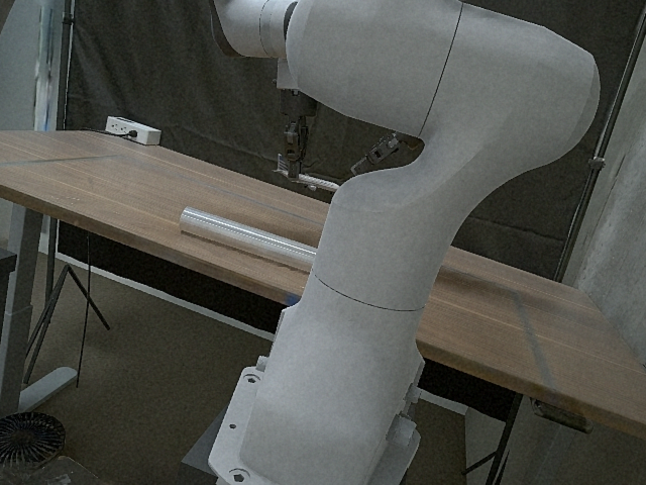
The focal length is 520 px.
Operator: how far away is point (396,330) from the camera in this shot
In millimetres, please. Answer in a sentence.
Robot: The z-distance from the camera to point (396,330) is 437 millimeters.
Operator: Depth of the floor fan at (41,447) from the viewer? In millimetres, please. Answer in a sentence.
Robot: From the viewpoint of this photo, the floor fan at (41,447) is 1456 millimeters away.
Operator: Guess how far the whitish-grey tube at (266,246) is from the lens. In millimetres, please. Answer in a sentence.
Robot: From the lens, the whitish-grey tube at (266,246) is about 913 millimeters away.
